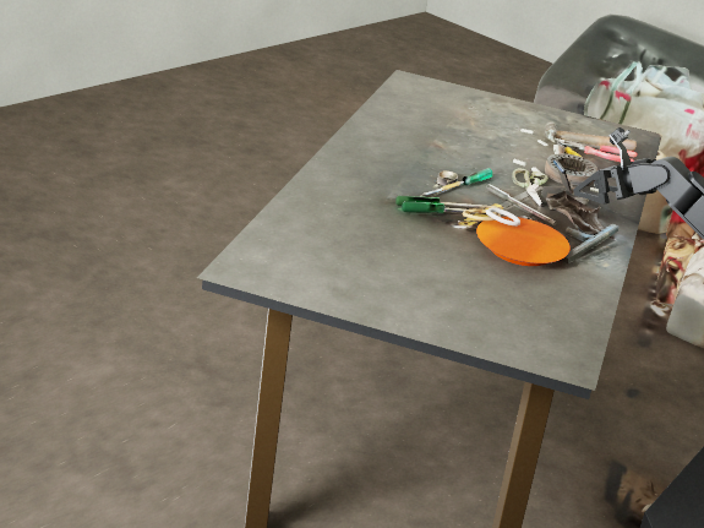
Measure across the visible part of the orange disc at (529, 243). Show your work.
Real size ≈ 20.3 cm
Endpoints: (477, 226), (565, 256)
Apparent size = √((565 − 477)² + (256 − 226)²) = 93 px
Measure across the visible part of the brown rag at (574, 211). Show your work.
Real size ≈ 14.1 cm
Endpoints: (546, 198), (601, 224)
Apparent size = √((601 − 546)² + (224 − 198)²) = 61 px
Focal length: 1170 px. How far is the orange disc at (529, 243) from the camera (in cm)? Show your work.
Distance from the camera = focal length × real size ÷ apparent size = 1170 × 20.3 ÷ 93 = 255.4 cm
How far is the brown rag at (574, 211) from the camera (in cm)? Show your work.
Distance from the camera = focal length × real size ÷ apparent size = 1170 × 14.1 ÷ 61 = 270.4 cm
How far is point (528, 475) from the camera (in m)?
2.42
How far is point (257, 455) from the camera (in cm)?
256.4
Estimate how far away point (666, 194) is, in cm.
229.8
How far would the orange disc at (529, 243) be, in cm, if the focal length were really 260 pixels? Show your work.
Distance from the camera = focal length × real size ÷ apparent size = 260 × 20.3 ÷ 93 = 56.8 cm
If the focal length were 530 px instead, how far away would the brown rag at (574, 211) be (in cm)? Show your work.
Distance from the camera = focal length × real size ÷ apparent size = 530 × 14.1 ÷ 61 = 122.5 cm
